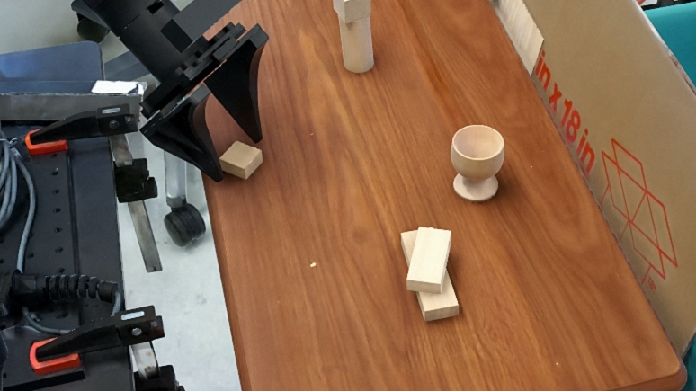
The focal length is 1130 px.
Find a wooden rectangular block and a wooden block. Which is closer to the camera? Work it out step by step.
Wooden rectangular block: pixel (427, 270), depth ≈ 94.4 cm
Wooden block: pixel (236, 164), depth ≈ 105.6 cm
Comparison: 94.4 < 105.6
Closer: wooden rectangular block
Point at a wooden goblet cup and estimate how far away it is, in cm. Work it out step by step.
Location: (475, 162)
Endpoints: (477, 124), (477, 202)
Size in pixels = 202 - 124 = 78 px
True size ≈ 7.1 cm
Depth = focal length * true size / size in pixels = 1130 * 7.1 / 78 = 102.9 cm
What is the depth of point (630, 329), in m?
0.935
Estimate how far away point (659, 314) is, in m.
0.968
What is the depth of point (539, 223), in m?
1.022
